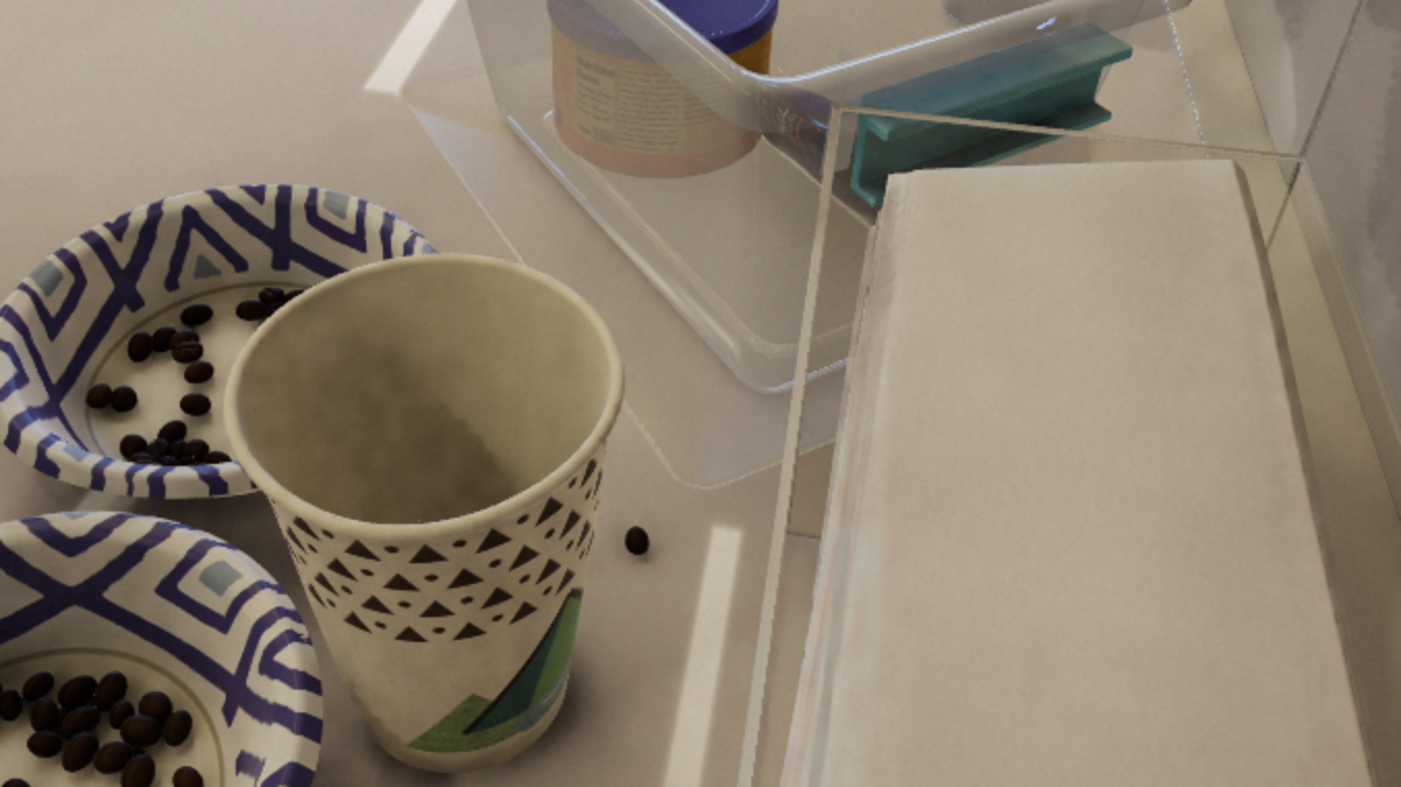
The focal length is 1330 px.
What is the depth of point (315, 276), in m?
0.485
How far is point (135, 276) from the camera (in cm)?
46.9
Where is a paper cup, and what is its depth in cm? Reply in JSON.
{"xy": [441, 643], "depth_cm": 29.7}
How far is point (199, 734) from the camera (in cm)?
34.9
